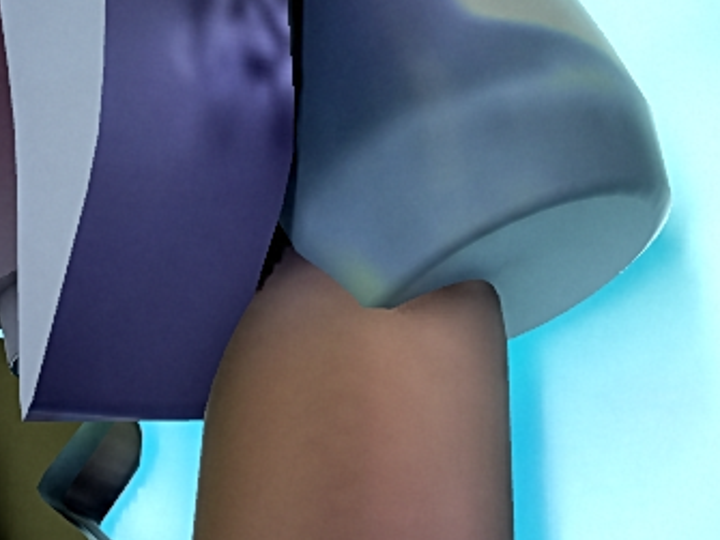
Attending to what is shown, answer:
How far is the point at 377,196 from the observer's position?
21.7 cm

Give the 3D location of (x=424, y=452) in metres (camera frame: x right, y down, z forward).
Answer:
(0.009, 0.025, 0.216)

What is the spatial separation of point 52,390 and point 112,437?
4.6cm

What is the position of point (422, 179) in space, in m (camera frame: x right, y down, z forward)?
(0.009, -0.012, 0.214)

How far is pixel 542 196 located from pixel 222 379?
0.055 meters

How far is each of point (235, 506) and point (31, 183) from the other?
0.178ft

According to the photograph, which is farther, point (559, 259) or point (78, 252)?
point (559, 259)

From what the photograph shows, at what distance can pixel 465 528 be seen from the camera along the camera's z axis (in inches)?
8.47

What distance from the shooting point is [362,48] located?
0.729 ft

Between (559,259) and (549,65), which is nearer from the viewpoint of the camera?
(549,65)

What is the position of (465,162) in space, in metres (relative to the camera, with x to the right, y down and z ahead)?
(0.014, -0.015, 0.213)

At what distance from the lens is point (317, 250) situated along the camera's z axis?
8.92 inches

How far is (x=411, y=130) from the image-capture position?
21.5 centimetres

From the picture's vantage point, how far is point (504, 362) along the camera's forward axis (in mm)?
237

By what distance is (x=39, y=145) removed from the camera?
221 millimetres

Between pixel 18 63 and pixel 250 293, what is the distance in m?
0.048

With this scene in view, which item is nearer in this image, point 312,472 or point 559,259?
point 312,472

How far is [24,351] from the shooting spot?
22.1cm

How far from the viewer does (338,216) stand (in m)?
0.221

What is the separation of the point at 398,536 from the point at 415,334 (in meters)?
0.030
